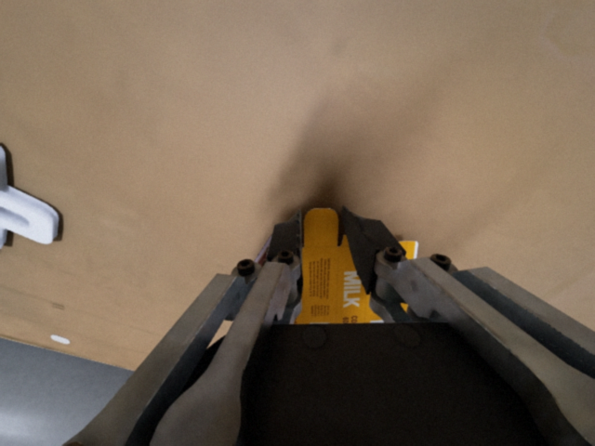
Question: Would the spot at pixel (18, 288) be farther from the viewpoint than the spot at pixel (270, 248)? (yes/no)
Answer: yes

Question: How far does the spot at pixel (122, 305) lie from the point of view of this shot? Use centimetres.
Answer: 20.6

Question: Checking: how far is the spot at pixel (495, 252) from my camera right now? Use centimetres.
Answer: 15.2

